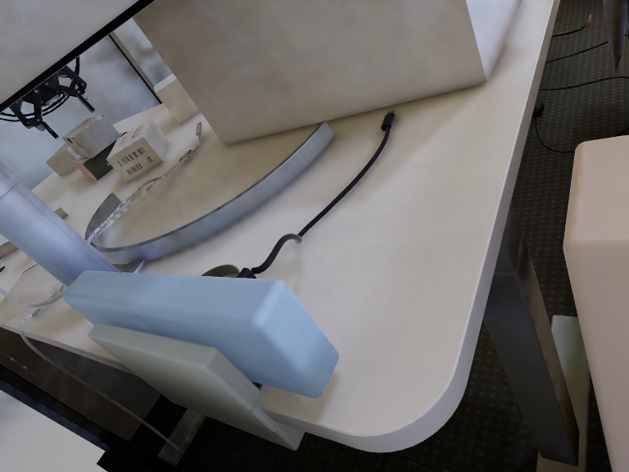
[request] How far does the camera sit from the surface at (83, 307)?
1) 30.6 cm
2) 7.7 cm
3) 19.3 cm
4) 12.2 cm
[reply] 1
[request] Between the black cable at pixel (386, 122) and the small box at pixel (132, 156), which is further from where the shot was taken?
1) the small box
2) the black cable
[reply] 1
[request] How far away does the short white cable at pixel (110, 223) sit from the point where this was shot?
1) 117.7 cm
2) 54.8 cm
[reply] 2
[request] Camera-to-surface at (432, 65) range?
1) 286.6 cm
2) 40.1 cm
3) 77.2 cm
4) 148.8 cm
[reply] 2
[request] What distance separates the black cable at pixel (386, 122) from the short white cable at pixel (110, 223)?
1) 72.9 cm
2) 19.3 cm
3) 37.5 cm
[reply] 3
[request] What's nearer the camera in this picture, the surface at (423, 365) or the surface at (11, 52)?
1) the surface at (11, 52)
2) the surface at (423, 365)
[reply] 2
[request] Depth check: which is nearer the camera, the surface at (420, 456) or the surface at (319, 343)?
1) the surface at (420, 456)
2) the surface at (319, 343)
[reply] 2
